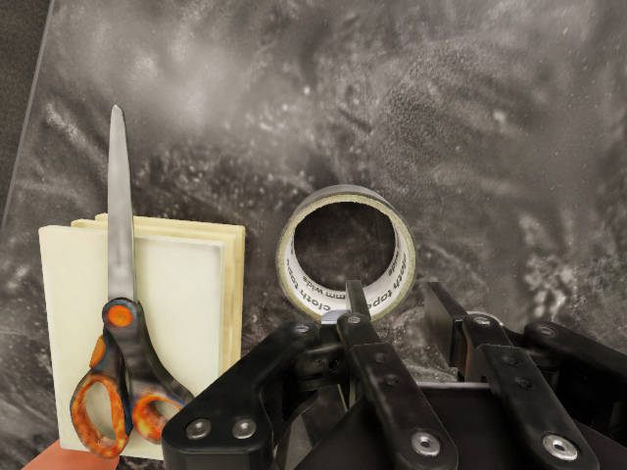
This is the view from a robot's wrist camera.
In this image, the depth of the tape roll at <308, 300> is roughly 8.8 inches.
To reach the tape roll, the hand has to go left.
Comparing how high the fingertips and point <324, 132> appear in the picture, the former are lower.
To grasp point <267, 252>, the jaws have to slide left.
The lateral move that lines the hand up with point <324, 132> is 1.4 inches left.
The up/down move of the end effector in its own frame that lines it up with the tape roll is 1.0 inches down.
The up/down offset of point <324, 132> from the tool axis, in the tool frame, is 3.2 inches up.
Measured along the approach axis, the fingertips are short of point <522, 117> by 3.6 inches.
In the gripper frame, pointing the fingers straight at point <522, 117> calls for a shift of 3.9 inches right and 3.6 inches up.
